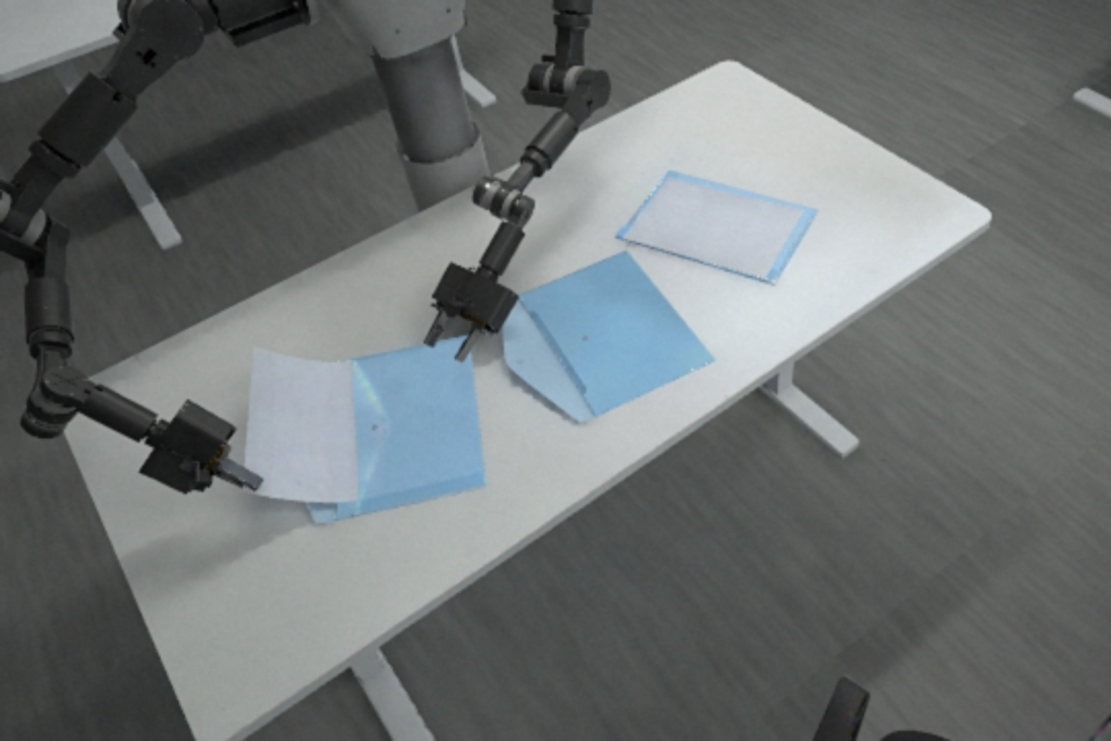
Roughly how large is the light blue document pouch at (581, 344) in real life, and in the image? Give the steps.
True size ≈ 31.3 cm
Opposite edges: (518, 374), (670, 303)
Size in the image = √((670 − 518)² + (374 − 303)²) = 168 px
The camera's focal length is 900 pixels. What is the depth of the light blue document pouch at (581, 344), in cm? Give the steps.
Depth = focal length × true size ÷ size in the image = 900 × 31.3 ÷ 168 = 167.7 cm
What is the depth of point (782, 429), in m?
2.408
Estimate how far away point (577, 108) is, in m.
1.742
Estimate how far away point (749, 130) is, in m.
2.002
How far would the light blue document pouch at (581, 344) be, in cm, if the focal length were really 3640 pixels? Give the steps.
Depth = focal length × true size ÷ size in the image = 3640 × 31.3 ÷ 168 = 678.2 cm
